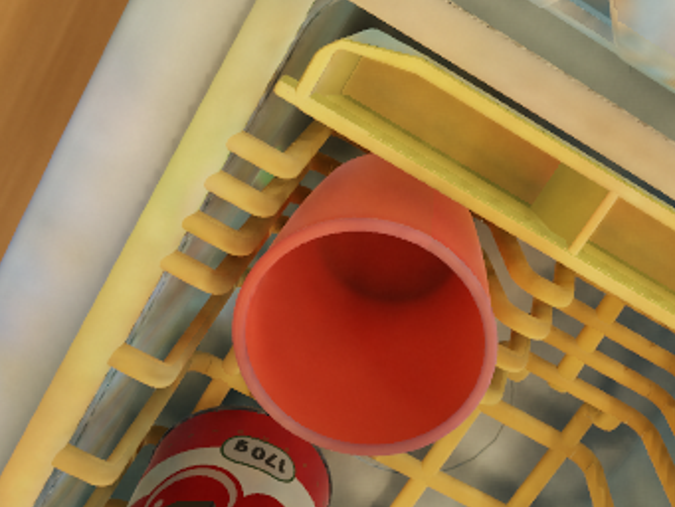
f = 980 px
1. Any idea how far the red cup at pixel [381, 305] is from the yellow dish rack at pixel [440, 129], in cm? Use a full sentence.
The vector from the red cup at pixel [381, 305] to the yellow dish rack at pixel [440, 129] has a length of 4.0 cm.
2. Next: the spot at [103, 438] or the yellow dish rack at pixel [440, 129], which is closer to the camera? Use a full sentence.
From the camera's viewpoint, the closer of the spot at [103, 438] and the yellow dish rack at pixel [440, 129] is the yellow dish rack at pixel [440, 129].
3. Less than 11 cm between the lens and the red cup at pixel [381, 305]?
no
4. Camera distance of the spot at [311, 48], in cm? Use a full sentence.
The camera's distance to the spot at [311, 48] comes out to 18.6 cm.
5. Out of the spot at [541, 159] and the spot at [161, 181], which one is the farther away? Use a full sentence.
Between the spot at [541, 159] and the spot at [161, 181], the greater distance from the camera belongs to the spot at [541, 159].
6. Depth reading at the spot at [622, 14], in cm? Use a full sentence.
In this image, the depth of the spot at [622, 14] is roughly 13.9 cm.
